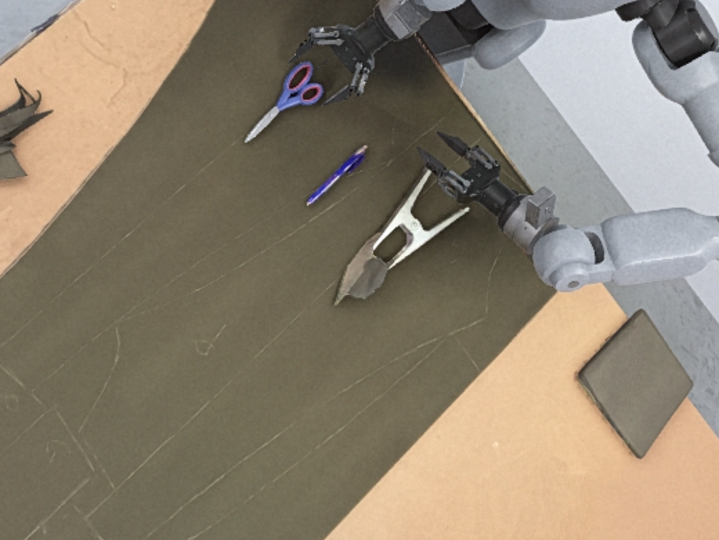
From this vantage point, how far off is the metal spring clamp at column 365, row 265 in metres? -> 2.82 m
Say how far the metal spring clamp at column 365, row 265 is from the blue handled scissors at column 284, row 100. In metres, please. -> 0.30 m
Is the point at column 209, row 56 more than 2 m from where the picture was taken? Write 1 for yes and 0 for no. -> 1
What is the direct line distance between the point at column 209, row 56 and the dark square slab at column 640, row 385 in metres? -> 0.97 m
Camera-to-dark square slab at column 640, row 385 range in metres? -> 3.04 m
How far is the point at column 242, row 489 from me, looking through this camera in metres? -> 2.69 m
